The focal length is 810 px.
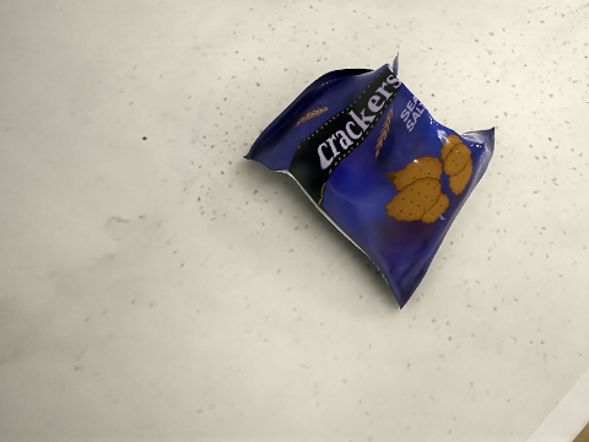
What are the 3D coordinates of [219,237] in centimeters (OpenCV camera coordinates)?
(-4.9, 1.1, 53.0)

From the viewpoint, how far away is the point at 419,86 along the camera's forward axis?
558 millimetres

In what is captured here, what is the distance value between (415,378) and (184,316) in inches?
5.88

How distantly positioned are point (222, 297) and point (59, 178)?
14.1 cm

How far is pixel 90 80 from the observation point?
575 millimetres

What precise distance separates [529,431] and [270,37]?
318 millimetres

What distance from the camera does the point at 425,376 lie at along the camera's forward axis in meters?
0.49

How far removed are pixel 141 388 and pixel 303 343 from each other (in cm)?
10.3

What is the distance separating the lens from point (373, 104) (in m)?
0.48

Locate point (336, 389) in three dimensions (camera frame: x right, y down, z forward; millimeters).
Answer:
(26, 103, 492)

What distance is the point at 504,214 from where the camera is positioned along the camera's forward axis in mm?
523

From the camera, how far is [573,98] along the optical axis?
548 mm

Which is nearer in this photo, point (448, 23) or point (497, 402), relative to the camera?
point (497, 402)

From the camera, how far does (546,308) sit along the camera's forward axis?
501 millimetres

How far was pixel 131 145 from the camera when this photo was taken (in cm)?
55.6

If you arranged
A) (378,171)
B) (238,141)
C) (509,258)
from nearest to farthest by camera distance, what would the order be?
(378,171), (509,258), (238,141)
